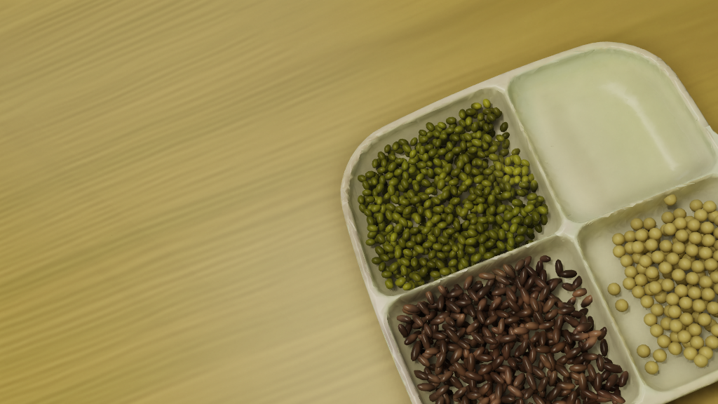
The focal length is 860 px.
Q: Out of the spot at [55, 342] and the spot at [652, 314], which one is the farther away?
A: The spot at [55, 342] is more distant.
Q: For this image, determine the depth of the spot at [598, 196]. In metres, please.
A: Looks like 0.395 m.
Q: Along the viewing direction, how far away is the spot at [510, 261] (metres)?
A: 0.385 m from the camera.
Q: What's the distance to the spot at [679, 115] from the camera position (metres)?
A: 0.391 m from the camera.
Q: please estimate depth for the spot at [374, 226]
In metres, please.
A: Maybe 0.401 m.
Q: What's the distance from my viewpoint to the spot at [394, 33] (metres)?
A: Close to 0.449 m.
